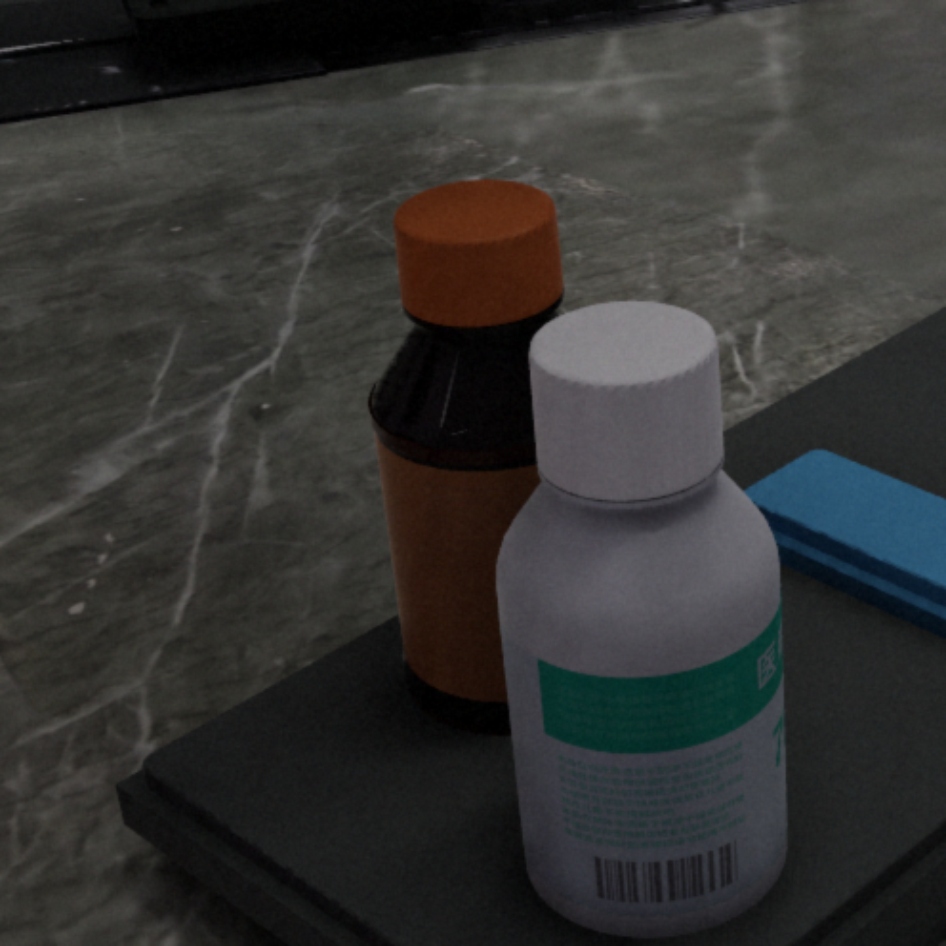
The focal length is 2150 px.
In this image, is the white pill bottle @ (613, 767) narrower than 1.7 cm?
Nope
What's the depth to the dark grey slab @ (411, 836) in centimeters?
37.2 cm or so.
